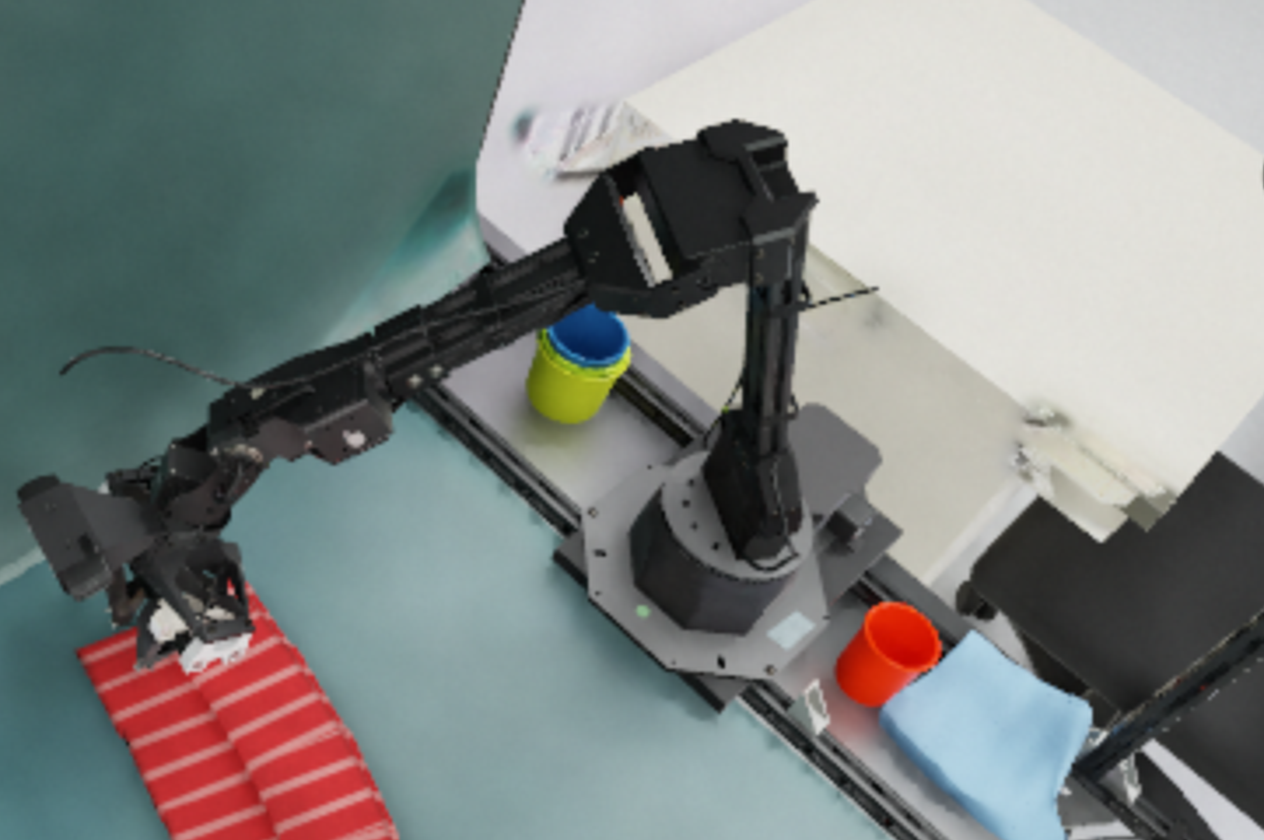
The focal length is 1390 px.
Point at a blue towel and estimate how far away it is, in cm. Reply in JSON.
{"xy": [1010, 743], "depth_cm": 110.4}
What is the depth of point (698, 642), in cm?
109.1
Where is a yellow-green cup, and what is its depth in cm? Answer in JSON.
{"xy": [575, 390], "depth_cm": 120.2}
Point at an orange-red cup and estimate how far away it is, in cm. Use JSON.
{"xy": [891, 649], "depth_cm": 113.9}
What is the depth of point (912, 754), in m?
1.093
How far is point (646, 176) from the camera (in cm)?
80.0
